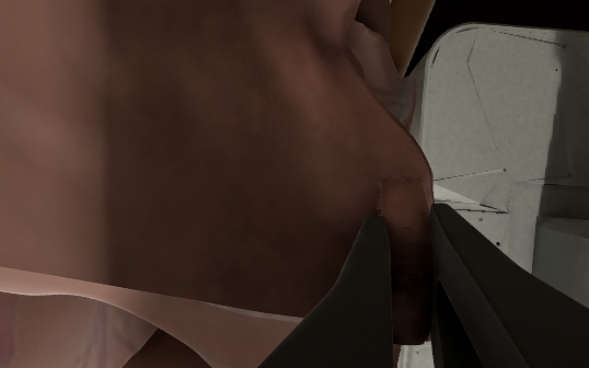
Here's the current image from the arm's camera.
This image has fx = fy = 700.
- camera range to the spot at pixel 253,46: 132 mm
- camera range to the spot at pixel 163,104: 117 mm
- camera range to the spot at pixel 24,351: 181 mm
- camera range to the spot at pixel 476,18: 931 mm
